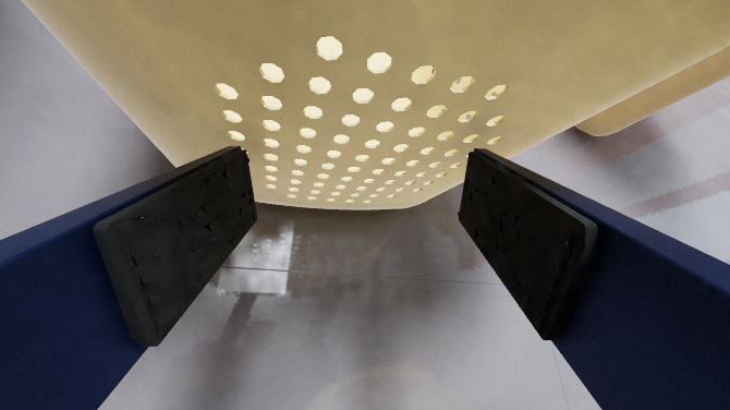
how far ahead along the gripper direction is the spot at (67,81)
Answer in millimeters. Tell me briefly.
It's 98 mm.
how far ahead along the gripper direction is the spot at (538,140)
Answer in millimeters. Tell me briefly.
It's 14 mm.
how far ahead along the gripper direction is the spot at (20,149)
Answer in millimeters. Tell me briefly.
It's 59 mm.
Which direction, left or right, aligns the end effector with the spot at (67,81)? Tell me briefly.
Left for the spot at (67,81).
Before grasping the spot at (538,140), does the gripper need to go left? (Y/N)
N
